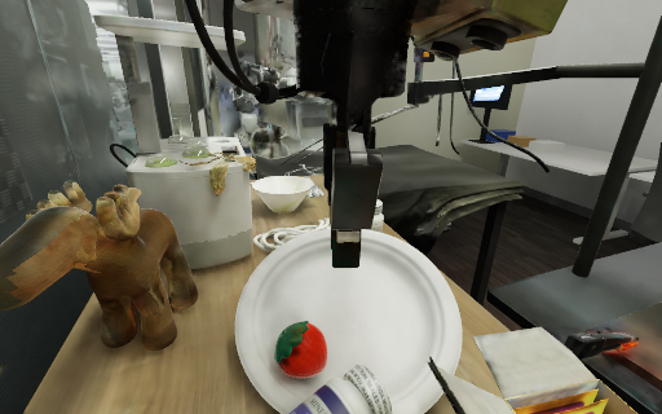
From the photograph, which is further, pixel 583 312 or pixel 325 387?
pixel 583 312

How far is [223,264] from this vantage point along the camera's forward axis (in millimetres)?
461

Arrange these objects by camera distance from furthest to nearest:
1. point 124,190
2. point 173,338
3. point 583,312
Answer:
point 583,312, point 173,338, point 124,190

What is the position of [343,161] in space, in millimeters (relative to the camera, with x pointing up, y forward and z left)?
(24, 167, -7)

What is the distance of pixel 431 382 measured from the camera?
10.28 inches

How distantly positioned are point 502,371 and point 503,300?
0.423 meters

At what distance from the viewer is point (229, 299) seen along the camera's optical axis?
388 millimetres

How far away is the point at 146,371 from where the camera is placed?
0.952ft

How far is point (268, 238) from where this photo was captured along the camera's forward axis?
534 mm

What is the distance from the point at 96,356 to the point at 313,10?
0.359 meters

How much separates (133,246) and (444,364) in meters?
0.284

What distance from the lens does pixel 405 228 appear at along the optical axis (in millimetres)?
1099

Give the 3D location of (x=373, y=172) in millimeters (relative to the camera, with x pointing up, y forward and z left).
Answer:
(18, 170, -23)

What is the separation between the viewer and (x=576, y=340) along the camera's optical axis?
42.2cm

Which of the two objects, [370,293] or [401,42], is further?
[370,293]

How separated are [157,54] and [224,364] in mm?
1448

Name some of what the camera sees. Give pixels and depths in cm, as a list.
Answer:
- brown toy moose [131,260]: 26.6 cm
- dried plant [217,180]: 39.9 cm
- white planter machine [215,242]: 43.3 cm
- red strawberry [309,361]: 25.6 cm
- white bowl [273,196]: 59.7 cm

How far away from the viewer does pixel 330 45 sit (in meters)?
0.179
